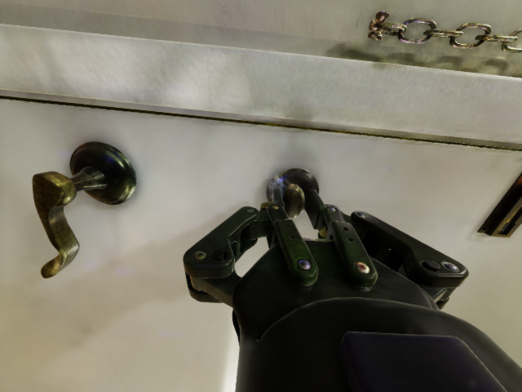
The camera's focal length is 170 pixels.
Prompt: In the gripper frame, what is the left/right and up/down move toward the spot at pixel (284, 139)? Write numbers in words.
Response: left one centimetre, up five centimetres

Prompt: Robot, is the spot at pixel (402, 192) under 5 centimetres from your finger tips?
Response: no

Prompt: Is the spot at pixel (145, 207) left or right of the robot hand?
Response: left

Prompt: Report the distance the spot at pixel (145, 207) lies ahead of the fingertips along the gripper's heading. Write numbers in words.
Response: two centimetres

Prompt: How far past the fingertips, in the pointing direction, is the spot at pixel (284, 139)? Write numbers in words.
Response: two centimetres

